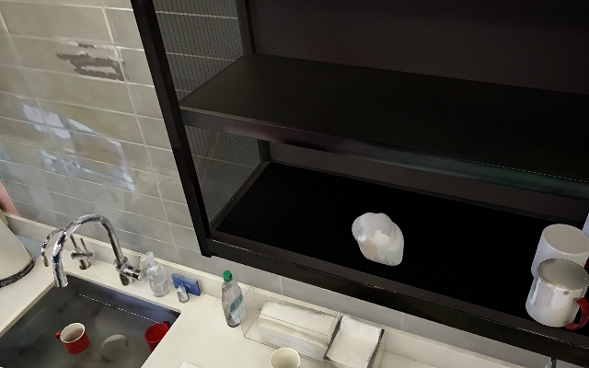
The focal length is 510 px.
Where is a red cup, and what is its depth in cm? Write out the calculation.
Position in the image: (75, 339)
Edges: (67, 326), (81, 351)
Size in the image = √((81 − 67)² + (351 − 326)²) = 29 px
Actual size ≈ 10.6 cm
Distance = focal length × actual size ÷ size in the image = 510 × 10.6 ÷ 29 = 186.4 cm
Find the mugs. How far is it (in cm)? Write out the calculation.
Position in the image: (552, 285)
Edges: (554, 327), (564, 259)
Size in the image = √((564 − 554)² + (327 − 259)²) = 69 px
Actual size ≈ 11.8 cm
Distance = focal length × actual size ÷ size in the image = 510 × 11.8 ÷ 69 = 87.2 cm
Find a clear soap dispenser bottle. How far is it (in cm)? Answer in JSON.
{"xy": [154, 267], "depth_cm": 178.5}
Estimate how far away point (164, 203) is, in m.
1.651
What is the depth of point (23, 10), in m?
1.395
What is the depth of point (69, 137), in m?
1.651
